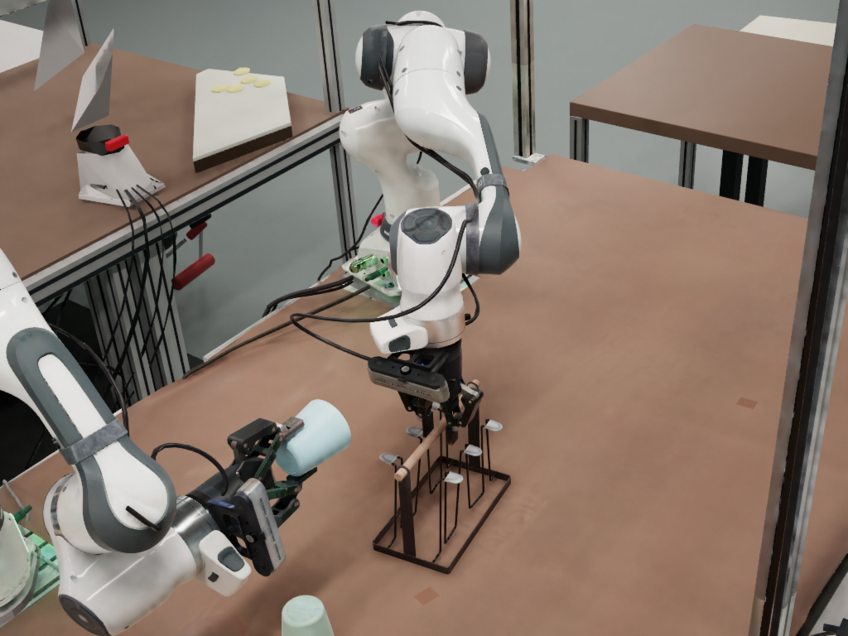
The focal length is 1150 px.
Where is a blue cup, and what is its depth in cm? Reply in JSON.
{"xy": [319, 421], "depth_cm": 146.7}
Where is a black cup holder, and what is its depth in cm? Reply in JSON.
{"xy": [405, 522], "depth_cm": 169.0}
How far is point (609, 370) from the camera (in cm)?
210.8
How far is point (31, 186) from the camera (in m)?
2.971
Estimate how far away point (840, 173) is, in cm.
109.5
